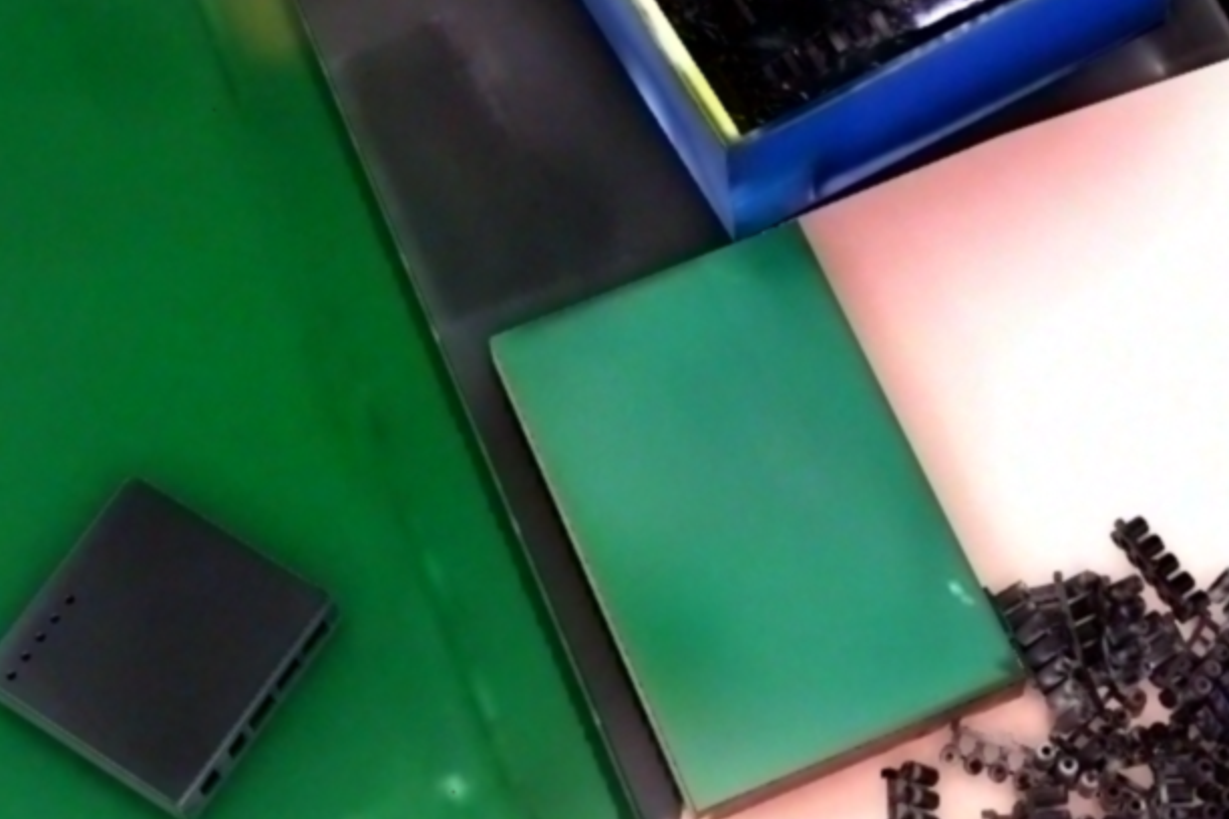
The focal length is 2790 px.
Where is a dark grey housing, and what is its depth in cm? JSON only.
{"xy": [157, 715], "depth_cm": 117.0}
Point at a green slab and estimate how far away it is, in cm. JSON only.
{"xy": [648, 443], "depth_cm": 116.1}
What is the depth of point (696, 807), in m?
1.09
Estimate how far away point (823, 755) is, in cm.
110.0
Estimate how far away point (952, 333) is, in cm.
120.0
